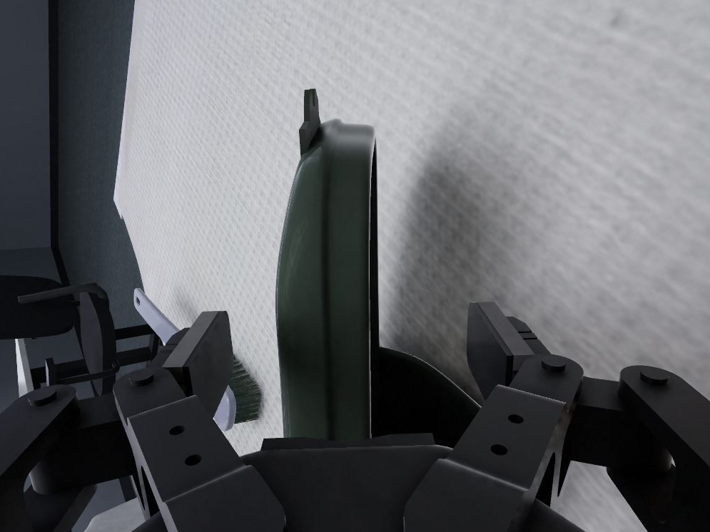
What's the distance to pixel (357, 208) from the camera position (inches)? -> 5.7 inches
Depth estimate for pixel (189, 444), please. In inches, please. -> 3.1 inches
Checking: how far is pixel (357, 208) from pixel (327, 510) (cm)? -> 9.1 centimetres
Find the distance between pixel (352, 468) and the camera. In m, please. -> 0.080 metres
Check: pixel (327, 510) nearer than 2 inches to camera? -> Nope
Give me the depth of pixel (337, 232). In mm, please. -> 144 millimetres
